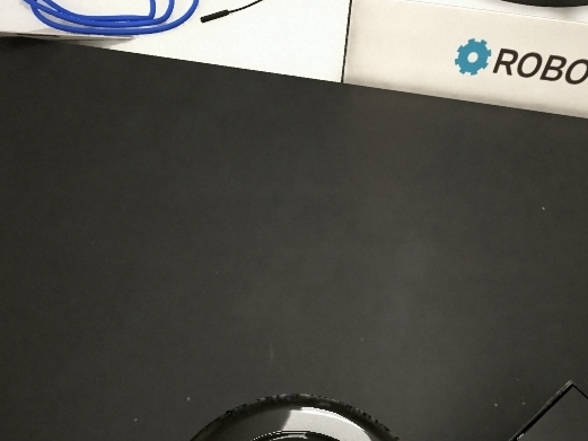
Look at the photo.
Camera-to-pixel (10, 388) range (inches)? 14.4 in
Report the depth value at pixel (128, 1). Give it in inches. 27.1 in
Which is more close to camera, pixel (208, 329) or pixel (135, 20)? pixel (208, 329)
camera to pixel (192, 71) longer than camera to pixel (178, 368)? yes
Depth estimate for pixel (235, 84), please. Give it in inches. 21.9 in
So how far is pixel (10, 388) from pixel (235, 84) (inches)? 13.3 in
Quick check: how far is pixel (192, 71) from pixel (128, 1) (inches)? 7.9 in
